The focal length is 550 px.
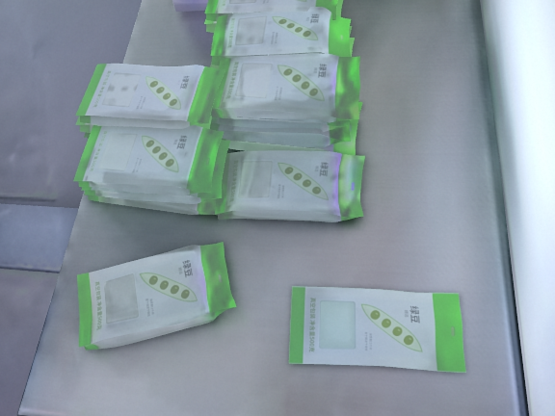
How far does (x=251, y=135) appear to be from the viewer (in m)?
1.068

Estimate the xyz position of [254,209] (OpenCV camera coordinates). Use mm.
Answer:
(-42, 3, 1001)

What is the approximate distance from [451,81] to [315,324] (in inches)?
22.89

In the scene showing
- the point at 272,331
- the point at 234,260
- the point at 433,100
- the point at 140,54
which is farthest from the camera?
the point at 140,54

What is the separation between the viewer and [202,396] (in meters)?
0.882

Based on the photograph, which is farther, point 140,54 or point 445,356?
point 140,54

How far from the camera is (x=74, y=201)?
203.3 centimetres

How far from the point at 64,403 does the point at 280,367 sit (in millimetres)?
369

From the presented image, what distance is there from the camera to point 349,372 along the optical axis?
880mm

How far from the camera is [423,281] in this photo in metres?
0.941

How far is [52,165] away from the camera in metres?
2.130

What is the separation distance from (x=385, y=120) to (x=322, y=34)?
0.213 m

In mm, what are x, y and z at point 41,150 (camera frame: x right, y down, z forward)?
(-958, -233, 2173)

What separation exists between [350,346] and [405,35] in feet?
2.300

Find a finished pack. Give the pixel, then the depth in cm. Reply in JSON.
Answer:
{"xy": [288, 193], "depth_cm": 101.1}

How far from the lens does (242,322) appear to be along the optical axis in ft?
3.072

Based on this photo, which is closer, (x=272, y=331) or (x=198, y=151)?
(x=272, y=331)

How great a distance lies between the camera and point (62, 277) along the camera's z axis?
39.83 inches
